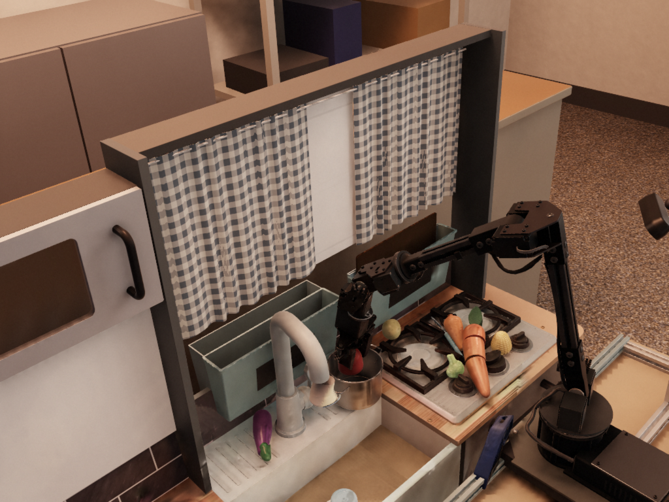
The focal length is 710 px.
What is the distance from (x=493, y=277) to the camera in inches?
74.50

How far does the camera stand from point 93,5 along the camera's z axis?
85.36 inches

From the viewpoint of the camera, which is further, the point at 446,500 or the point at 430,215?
the point at 430,215

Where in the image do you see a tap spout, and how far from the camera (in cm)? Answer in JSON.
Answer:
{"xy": [317, 366], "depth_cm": 94.2}

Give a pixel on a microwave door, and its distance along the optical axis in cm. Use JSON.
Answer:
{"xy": [52, 289], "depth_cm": 75.0}

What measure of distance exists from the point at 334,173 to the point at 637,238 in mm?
1865

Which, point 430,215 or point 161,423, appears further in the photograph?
point 430,215

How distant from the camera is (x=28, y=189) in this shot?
72.53 inches

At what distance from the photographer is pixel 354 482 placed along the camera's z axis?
44.95 inches

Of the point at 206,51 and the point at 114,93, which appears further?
the point at 206,51

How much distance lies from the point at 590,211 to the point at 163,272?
229.9cm

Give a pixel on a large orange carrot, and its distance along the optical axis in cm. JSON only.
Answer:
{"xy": [477, 365], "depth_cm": 117.8}

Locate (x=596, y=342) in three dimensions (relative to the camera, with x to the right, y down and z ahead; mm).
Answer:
(774, 271, 2110)

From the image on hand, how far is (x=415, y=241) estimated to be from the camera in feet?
4.283

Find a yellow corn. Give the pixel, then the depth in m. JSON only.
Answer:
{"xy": [499, 341], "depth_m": 1.240}

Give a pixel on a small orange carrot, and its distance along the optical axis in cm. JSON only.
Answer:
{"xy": [456, 330], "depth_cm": 125.3}

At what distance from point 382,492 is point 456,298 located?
0.416 m

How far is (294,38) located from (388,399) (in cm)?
182.2

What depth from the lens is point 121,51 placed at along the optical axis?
188.7cm

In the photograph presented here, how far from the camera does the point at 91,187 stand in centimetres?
78.4

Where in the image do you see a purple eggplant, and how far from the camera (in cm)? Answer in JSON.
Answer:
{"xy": [264, 433], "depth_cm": 109.4}

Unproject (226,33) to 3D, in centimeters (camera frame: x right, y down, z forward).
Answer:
(-40.2, -80.8, 265.8)

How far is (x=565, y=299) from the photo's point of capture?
91.1 centimetres
